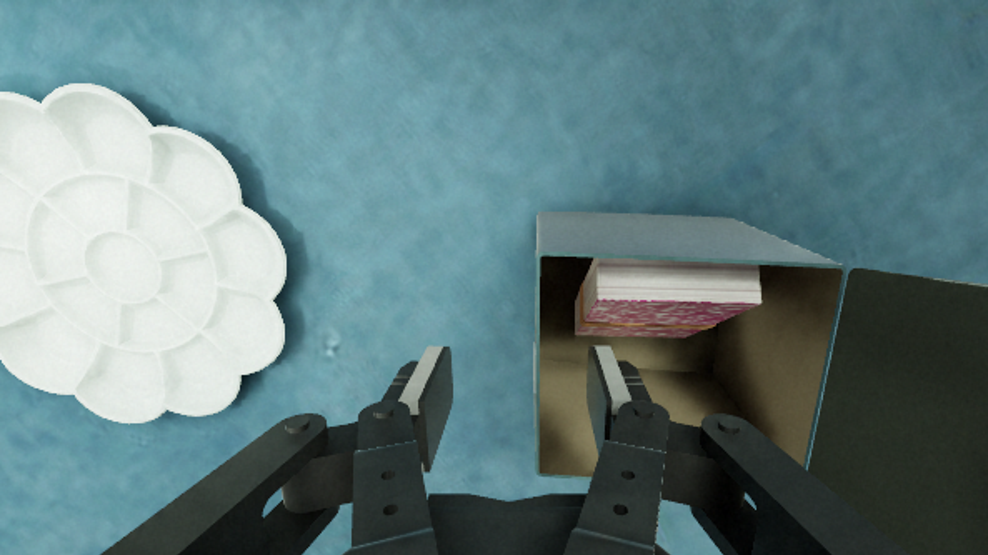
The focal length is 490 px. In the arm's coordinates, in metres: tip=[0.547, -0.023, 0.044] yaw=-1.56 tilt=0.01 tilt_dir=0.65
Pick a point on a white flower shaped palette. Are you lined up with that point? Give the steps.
White flower shaped palette: pixel (167, 327)
Where the gripper would land: (525, 282)
Offset right in the image ≈ -0.199 m
Offset up in the image ≈ -0.027 m
Image right, in the arm's axes = (cos(yaw), sin(yaw)) = (cos(-1.56), sin(-1.56)) = (0.011, -1.000)
Image up, in the arm's axes = (-sin(yaw), cos(yaw)) = (1.000, 0.011)
Move = offset right × image right + offset up × image up = -0.199 × (0.011, -1.000) + (-0.027) × (1.000, 0.011) = (-0.029, 0.199) m
Goal = tip + move = (0.547, -0.023) + (-0.029, 0.199) = (0.518, 0.176) m
Distance to move = √((-0.029)² + 0.199²) = 0.201 m
Lined up (within 0.02 m)? 0.201 ≥ 0.02, so no
